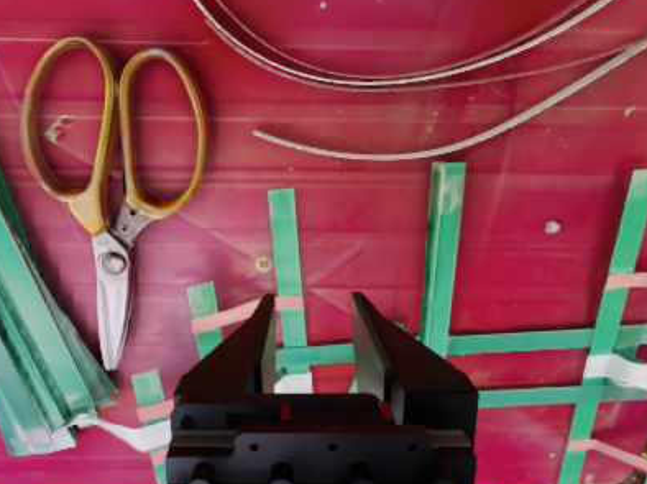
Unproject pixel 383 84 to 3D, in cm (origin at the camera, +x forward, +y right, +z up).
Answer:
(22.8, 3.3, 8.9)

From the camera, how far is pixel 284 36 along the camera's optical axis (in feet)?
0.70

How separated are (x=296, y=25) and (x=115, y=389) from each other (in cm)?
27.6

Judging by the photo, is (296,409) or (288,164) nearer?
(296,409)

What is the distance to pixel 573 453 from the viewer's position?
1.196 ft

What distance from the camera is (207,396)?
11.9cm

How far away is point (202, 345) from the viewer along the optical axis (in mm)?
267

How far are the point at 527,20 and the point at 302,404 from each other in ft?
0.73

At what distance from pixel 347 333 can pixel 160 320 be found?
13.2 centimetres

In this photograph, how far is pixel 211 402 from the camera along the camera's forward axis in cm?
11.7

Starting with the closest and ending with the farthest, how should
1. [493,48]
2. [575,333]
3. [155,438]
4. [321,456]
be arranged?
[321,456] < [493,48] < [155,438] < [575,333]

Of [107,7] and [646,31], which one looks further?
[646,31]

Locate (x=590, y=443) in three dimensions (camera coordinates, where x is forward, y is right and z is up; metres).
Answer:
(0.360, 0.213, -0.161)

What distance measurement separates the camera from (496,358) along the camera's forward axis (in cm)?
32.0

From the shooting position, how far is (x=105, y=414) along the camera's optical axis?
0.32 m

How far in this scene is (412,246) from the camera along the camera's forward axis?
0.899 ft

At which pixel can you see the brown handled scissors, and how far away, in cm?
(117, 309), 26.5 cm

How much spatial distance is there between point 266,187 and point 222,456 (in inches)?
6.60
